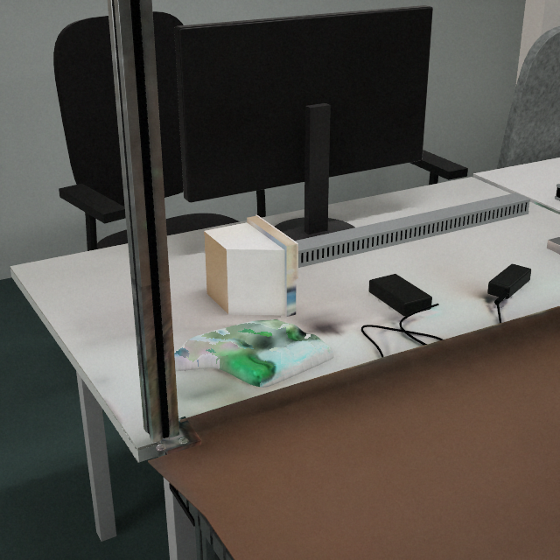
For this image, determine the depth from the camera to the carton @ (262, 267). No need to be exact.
1.5 metres

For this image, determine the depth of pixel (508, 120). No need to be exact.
2.3 metres

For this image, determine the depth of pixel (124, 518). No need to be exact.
2.1 metres

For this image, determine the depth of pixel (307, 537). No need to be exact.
1.0 metres

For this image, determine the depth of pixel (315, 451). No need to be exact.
1.2 metres

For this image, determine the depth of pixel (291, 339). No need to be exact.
1.4 metres

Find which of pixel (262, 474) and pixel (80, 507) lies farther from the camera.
pixel (80, 507)

